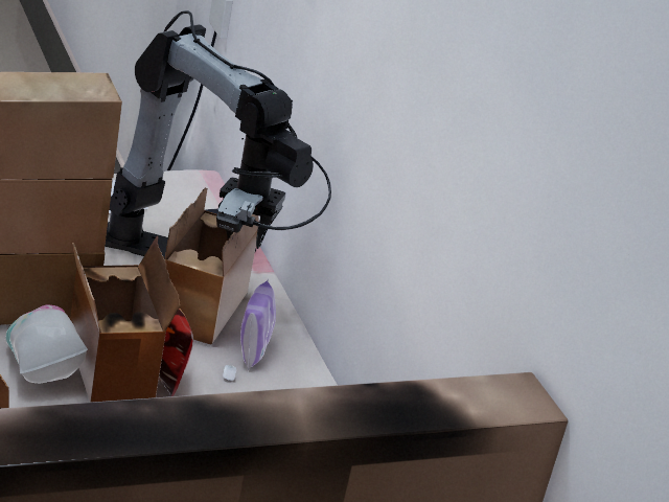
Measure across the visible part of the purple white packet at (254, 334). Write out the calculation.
True size ≈ 15.2 cm
Edges: (246, 365), (269, 283)
Apparent size = sqrt((269 - 246)^2 + (365 - 283)^2) = 85 px
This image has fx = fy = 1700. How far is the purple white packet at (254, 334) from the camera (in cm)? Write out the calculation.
Depth = focal length * true size / apparent size = 1700 * 15.2 / 85 = 304.0 cm
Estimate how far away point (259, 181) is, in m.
2.87
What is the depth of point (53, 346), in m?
2.71
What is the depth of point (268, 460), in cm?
202.8
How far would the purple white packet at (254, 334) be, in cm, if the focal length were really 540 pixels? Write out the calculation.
Depth = focal length * true size / apparent size = 540 * 15.2 / 85 = 96.6 cm
